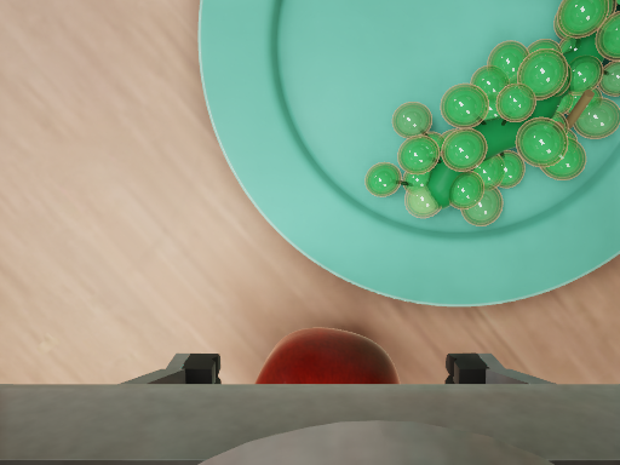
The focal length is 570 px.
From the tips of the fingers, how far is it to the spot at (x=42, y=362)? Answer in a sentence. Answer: Distance is 17.4 centimetres.
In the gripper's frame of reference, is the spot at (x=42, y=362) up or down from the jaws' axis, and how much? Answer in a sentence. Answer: You'd move 3.1 centimetres down.
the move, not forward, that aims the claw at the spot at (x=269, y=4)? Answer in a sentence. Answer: Translate 2.6 centimetres left and 14.1 centimetres up.
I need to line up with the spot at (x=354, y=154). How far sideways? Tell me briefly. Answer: 1.3 centimetres right, roughly.
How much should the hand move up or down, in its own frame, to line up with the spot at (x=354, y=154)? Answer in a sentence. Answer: Offset is 7.4 centimetres up.
